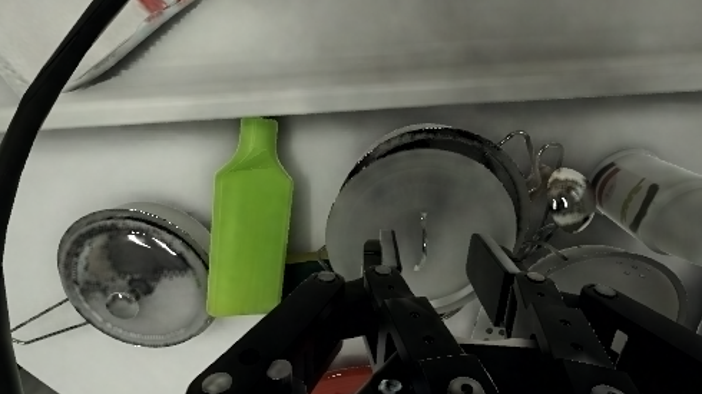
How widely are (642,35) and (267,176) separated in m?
0.201

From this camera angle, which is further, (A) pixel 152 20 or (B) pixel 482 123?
(B) pixel 482 123

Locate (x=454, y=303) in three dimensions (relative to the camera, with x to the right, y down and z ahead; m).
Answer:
(0.059, 0.061, 0.211)

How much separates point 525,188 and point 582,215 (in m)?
0.044

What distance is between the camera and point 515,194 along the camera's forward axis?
192 millimetres

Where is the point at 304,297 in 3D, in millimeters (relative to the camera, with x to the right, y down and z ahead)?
(-13, 29, 107)

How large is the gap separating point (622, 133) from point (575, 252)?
0.236ft

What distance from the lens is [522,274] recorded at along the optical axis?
0.123 metres

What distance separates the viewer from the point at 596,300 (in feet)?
0.361

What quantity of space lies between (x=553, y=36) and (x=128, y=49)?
212 mm

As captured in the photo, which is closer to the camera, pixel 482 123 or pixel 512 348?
pixel 512 348

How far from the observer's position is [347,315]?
0.114 m

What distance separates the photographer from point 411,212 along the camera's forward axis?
0.628ft

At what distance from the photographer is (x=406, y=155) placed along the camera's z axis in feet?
0.592

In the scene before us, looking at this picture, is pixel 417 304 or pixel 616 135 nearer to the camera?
pixel 417 304

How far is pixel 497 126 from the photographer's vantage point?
8.37 inches

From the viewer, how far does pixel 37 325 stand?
0.926 ft
